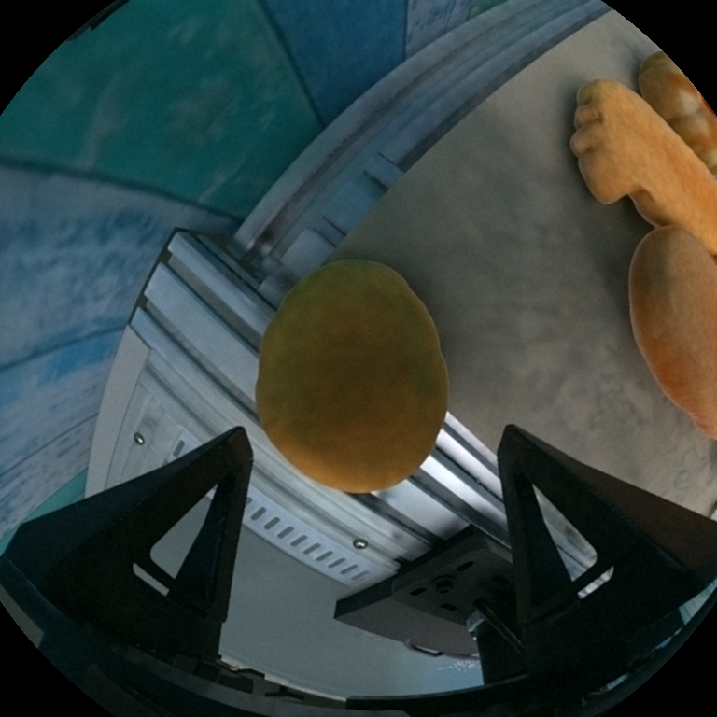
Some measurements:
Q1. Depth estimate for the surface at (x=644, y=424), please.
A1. Around 12.6 cm

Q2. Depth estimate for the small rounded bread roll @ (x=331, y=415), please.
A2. Around 9.1 cm

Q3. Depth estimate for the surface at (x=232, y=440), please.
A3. Around 8.3 cm

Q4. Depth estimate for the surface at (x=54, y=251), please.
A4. Around 6.1 cm

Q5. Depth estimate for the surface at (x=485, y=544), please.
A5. Around 12.7 cm

